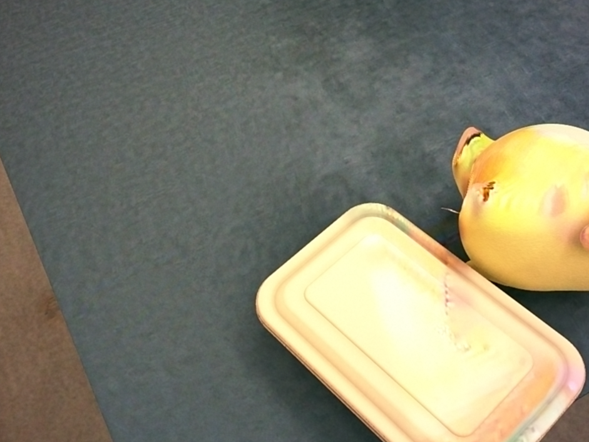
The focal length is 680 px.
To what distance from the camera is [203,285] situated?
533 mm

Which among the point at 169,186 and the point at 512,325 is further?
the point at 169,186

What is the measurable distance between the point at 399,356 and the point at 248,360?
12.3 cm

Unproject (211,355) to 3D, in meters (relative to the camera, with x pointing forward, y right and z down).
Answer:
(0.499, -0.061, 0.099)

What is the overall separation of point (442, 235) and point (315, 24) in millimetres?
283

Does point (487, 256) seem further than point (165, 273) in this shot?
No

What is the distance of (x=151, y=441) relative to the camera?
46.5 centimetres

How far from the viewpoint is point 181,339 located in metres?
0.507

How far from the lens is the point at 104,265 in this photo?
1.801ft

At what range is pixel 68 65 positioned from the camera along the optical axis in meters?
0.690

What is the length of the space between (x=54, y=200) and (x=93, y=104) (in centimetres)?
11.7

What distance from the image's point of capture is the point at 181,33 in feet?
2.322

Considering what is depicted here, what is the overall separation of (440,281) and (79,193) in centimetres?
32.5

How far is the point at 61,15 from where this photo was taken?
2.417 ft

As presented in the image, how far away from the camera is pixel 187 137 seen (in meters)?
0.624

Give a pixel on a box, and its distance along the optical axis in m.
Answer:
(415, 363), 0.419 m

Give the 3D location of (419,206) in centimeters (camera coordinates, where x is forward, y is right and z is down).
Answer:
(56.4, 10.4, -1.2)

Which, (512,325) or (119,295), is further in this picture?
(119,295)
